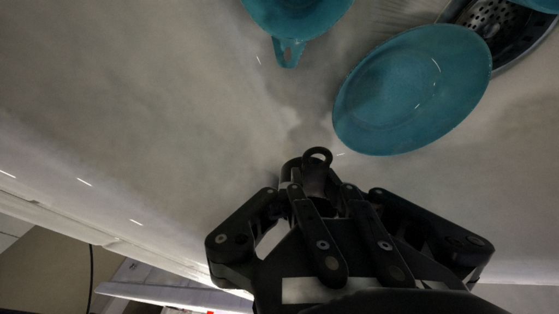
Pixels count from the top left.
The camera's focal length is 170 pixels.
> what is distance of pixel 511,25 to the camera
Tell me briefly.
Around 16.9 centimetres.
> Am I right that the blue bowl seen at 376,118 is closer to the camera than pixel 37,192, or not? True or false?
false
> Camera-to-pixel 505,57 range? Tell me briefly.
17.8 centimetres, roughly.
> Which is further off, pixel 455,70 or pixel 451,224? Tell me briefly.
Probably pixel 455,70.
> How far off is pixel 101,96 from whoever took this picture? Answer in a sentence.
It's 8.3 centimetres away.
